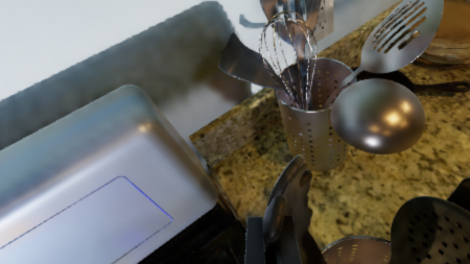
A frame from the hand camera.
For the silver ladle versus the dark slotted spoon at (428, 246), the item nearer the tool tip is the dark slotted spoon.
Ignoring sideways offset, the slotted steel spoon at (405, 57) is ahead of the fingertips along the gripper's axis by 162 millimeters.
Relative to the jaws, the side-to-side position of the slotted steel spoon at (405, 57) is 155 millimeters right.
